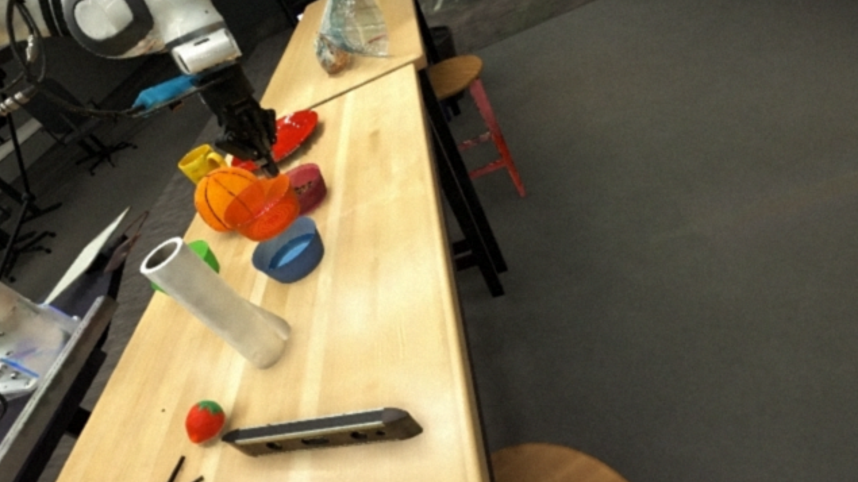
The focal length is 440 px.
Is the orange bowl at pixel (279,196) more than 240 millimetres in width? (yes/no)
No

Would the white hollow cylinder make it through a 110 millimetres-wide passage? (yes/no)
Yes

Depth comparison between the long dark block and the orange bowl at pixel (279,196): which is farther? Answer in a sentence.
The orange bowl lies farther out.

What is the longest measurement of the white hollow cylinder? Answer in a sentence.
I'd say 209 millimetres.

